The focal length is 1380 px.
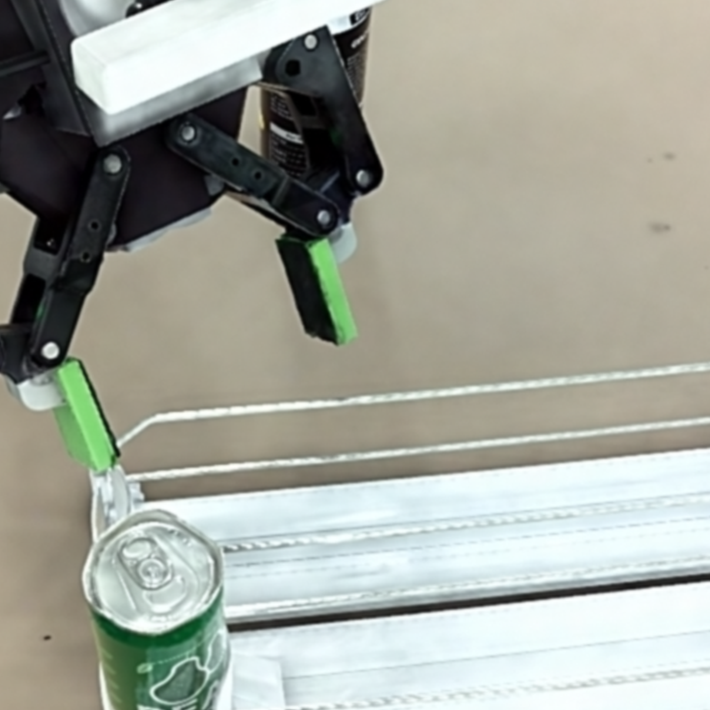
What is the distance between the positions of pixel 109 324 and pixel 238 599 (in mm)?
184

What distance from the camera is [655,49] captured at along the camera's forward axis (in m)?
0.901

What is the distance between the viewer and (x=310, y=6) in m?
0.316

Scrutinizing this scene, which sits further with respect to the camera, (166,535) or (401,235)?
(401,235)

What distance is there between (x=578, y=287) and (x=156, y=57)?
1.670ft

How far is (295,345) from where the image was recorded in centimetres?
74.4

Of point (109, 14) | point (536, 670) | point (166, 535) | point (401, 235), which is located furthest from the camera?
point (401, 235)

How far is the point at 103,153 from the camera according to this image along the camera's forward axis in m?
0.398

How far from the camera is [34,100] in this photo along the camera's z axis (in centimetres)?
38.7

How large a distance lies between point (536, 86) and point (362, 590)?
0.373 m

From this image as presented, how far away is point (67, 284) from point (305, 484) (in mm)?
312

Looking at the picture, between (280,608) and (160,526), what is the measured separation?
122mm

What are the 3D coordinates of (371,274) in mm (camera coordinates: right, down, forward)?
(9, -45, 777)

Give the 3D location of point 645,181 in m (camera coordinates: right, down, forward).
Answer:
(0.171, -0.102, 0.831)

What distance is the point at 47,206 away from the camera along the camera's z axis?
0.399 meters

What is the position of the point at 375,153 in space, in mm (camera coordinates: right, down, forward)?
(7, -65, 448)

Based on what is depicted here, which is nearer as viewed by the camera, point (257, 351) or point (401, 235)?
point (257, 351)

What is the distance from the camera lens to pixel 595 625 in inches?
25.49

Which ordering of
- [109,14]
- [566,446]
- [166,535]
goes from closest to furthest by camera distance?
[109,14] < [166,535] < [566,446]

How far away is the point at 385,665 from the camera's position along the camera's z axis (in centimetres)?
62.8

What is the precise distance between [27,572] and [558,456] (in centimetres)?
27.3

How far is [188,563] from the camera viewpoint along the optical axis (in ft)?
1.667
